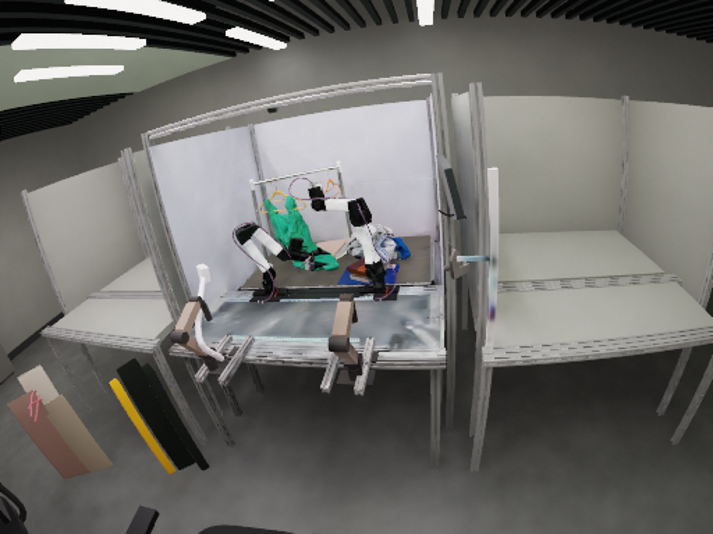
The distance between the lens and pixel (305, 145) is 7.9 feet.
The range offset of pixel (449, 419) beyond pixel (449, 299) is 1.0 feet.
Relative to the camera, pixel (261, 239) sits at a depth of 6.1 feet.
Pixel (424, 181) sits 7.8 feet from the camera.
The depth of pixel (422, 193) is 7.9 feet.
